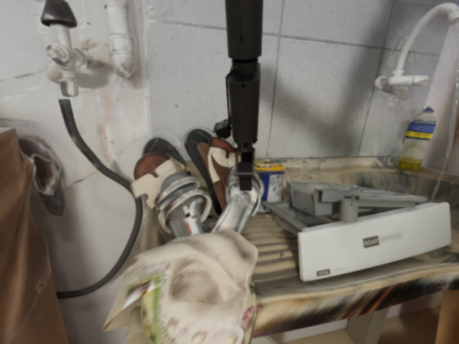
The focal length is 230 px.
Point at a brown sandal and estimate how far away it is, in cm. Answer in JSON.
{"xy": [150, 173], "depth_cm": 50.1}
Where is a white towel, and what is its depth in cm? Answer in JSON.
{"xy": [209, 310], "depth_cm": 21.9}
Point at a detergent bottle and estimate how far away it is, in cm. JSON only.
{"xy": [423, 122], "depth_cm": 78.5}
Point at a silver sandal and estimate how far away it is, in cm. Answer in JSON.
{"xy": [177, 208], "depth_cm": 44.4}
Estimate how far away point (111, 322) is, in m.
0.226
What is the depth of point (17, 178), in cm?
46.0
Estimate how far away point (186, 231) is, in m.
0.411
